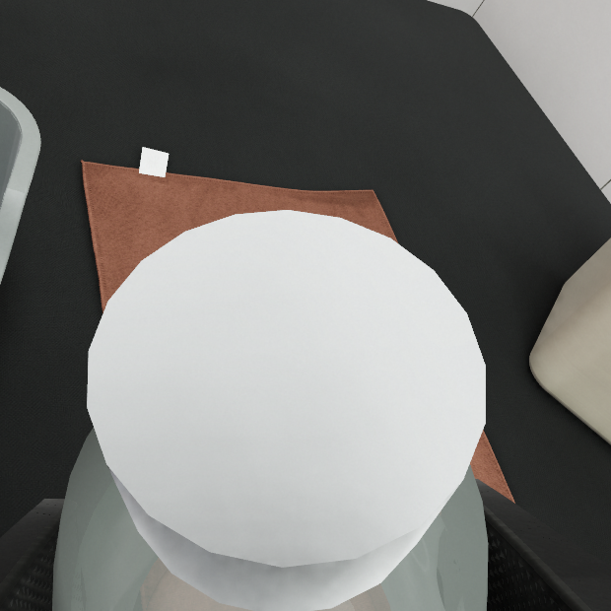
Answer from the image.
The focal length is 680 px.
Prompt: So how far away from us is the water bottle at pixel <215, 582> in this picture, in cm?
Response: 5.1

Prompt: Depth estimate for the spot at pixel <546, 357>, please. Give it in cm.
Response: 70.7

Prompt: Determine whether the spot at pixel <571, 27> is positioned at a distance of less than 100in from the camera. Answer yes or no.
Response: Yes.

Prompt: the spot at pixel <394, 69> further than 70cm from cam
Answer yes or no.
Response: Yes.

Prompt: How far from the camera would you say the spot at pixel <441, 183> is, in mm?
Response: 882

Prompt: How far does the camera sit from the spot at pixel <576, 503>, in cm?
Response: 64.8

